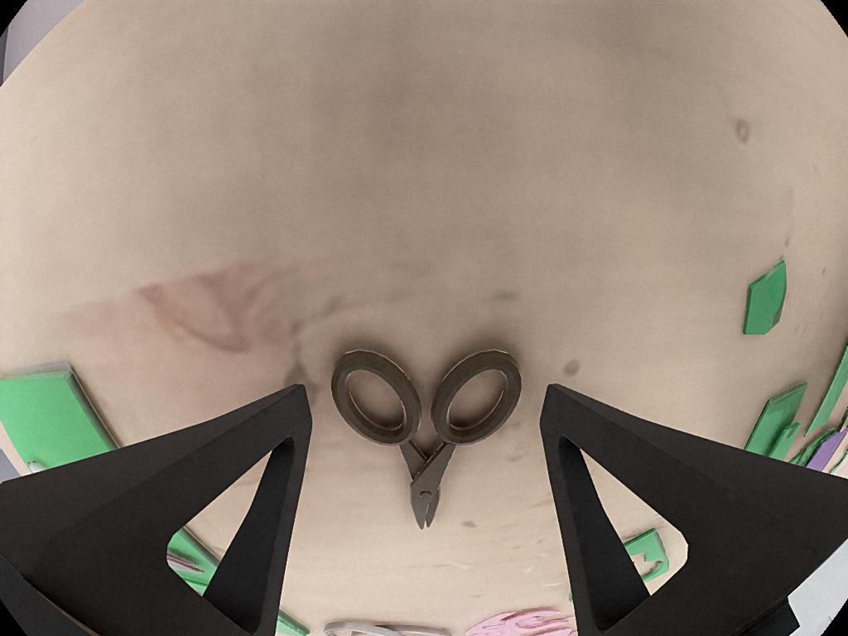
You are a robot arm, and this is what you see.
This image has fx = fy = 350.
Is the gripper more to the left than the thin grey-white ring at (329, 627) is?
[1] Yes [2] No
[2]
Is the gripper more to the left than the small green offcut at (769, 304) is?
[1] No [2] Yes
[2]
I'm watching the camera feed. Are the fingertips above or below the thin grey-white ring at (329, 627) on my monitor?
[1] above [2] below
[1]
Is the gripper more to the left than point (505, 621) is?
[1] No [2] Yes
[2]
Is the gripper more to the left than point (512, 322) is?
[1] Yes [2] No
[1]
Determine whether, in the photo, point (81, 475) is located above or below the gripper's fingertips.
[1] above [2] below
[2]
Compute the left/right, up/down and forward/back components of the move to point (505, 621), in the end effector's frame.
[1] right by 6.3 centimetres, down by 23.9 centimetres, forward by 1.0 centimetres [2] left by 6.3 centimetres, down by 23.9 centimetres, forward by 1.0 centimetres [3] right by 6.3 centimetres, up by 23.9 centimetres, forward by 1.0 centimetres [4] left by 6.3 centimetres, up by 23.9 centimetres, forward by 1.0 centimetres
[1]
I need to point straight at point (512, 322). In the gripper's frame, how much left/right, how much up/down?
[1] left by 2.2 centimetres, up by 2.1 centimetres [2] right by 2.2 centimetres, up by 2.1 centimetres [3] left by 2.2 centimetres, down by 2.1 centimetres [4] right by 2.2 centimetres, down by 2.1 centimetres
[2]
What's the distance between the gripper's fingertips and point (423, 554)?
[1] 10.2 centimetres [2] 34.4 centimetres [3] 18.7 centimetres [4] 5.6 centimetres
[1]
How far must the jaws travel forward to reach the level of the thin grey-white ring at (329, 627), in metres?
0.005 metres.
